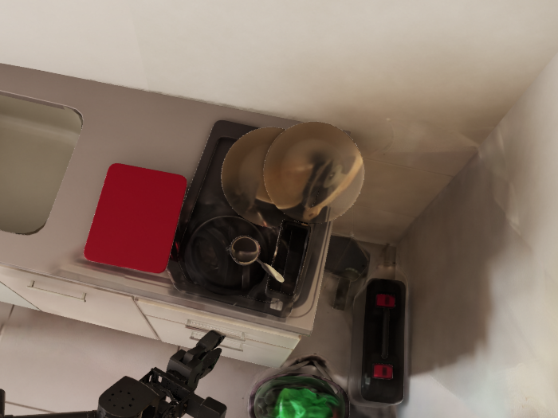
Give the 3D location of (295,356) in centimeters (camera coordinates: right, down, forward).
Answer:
(5.6, 50.5, 212.8)

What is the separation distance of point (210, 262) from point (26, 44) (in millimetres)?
657

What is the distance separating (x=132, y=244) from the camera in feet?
4.249

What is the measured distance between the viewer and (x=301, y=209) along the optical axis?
1374 millimetres

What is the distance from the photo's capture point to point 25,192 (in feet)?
5.104

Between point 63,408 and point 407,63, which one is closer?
point 407,63

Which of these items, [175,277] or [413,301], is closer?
[175,277]

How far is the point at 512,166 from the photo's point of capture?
130.6 cm

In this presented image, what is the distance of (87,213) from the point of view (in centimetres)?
138.7

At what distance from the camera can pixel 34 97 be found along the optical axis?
147.9 cm

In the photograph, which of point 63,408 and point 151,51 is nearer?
point 151,51

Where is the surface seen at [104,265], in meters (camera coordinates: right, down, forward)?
(-0.379, 0.123, 1.348)

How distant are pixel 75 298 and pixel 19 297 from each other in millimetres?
421

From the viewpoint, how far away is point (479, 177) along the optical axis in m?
1.495

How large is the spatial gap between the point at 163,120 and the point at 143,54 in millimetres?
170

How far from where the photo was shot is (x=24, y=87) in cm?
148.6

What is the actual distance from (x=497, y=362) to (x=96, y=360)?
135.2 centimetres

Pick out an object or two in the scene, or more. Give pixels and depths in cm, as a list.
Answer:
- small handled utensil [249,246]: 131.1 cm
- black toolbox [377,314]: 194.8 cm
